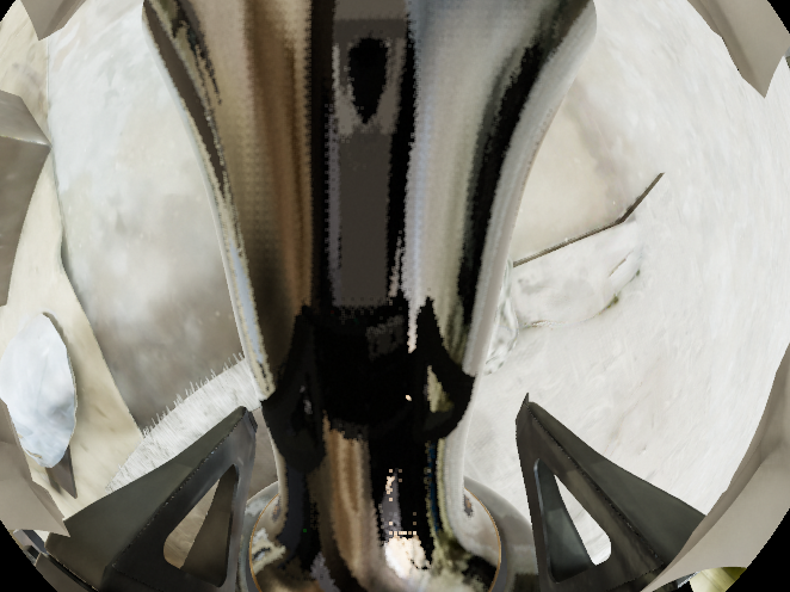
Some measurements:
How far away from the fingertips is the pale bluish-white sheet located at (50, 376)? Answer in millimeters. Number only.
366

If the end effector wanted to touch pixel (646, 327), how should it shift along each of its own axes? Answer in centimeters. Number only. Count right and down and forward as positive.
27, 8, 14

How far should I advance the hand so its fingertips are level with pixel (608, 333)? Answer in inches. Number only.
5

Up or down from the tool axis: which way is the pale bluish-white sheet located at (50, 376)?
down

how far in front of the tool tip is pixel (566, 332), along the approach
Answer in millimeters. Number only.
132

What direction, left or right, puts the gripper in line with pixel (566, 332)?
right

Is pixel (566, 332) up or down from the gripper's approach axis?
down

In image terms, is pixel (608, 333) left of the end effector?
No

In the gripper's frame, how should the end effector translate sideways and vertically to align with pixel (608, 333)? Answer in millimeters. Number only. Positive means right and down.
206, 77

